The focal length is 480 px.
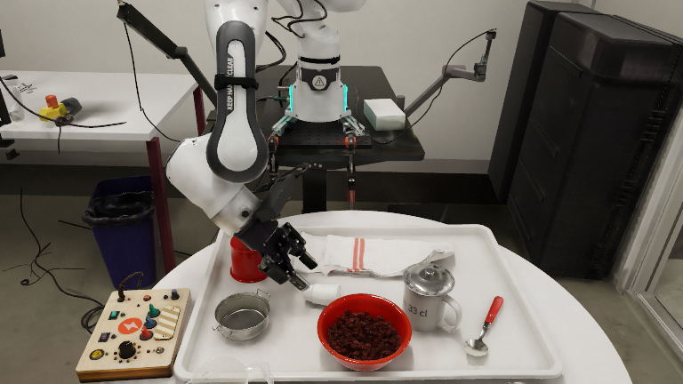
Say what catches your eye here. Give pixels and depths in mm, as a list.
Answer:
- red bowl (356, 302): 895 mm
- wooden busy board (145, 325): 857 mm
- small steel pot (237, 326): 895 mm

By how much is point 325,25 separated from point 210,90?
0.403 m

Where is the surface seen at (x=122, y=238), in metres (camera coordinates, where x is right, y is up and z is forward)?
(-0.876, -0.187, 1.925)

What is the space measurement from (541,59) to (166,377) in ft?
7.403

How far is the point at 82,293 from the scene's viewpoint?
2.046m

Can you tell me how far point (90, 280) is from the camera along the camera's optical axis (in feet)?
6.962

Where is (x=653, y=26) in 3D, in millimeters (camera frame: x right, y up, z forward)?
(1282, 682, 1981)

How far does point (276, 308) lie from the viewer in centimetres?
94.3

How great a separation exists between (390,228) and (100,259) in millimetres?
1674

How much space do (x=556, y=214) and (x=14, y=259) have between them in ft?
8.054

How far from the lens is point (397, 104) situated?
1488mm

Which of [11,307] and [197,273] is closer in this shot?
[197,273]

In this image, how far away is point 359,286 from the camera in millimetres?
1005

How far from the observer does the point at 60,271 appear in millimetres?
2170

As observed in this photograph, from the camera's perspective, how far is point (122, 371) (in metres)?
0.780

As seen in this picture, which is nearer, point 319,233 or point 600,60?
point 319,233

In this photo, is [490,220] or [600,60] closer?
[600,60]

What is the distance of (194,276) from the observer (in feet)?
3.375
